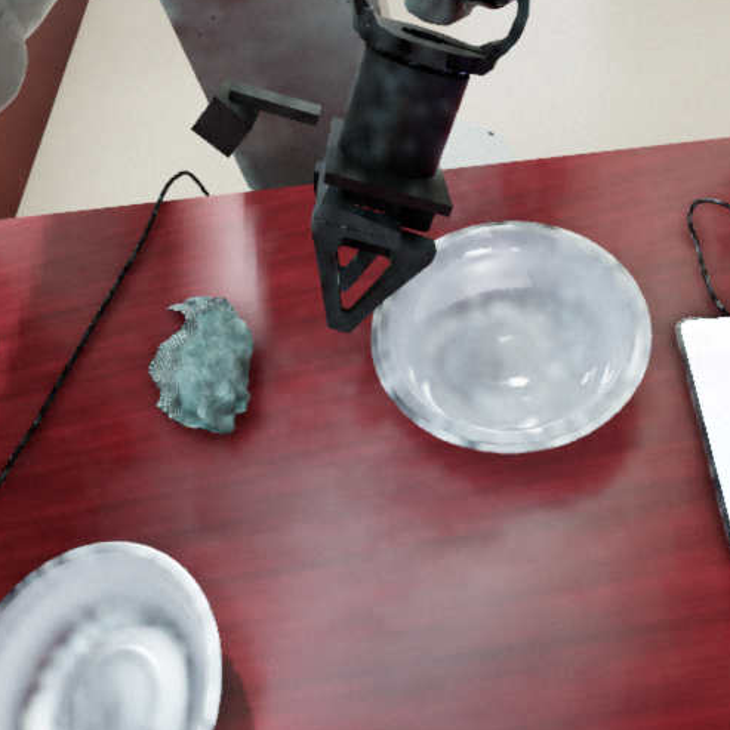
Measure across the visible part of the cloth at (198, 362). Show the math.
True size: about 8.1 cm
Edge pixels: (152, 360), (249, 366)
Size in pixels = sqrt((249 - 152)^2 + (366 - 360)^2) = 97 px
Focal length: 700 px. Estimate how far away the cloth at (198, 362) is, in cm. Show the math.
Depth = focal length * true size / size in pixels = 700 * 8.1 / 97 = 58.5 cm
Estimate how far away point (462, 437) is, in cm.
44.3
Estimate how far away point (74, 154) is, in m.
2.076
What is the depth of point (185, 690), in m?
0.443
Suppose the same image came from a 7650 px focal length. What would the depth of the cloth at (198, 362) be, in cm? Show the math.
Depth = focal length * true size / size in pixels = 7650 * 8.1 / 97 = 638.8 cm
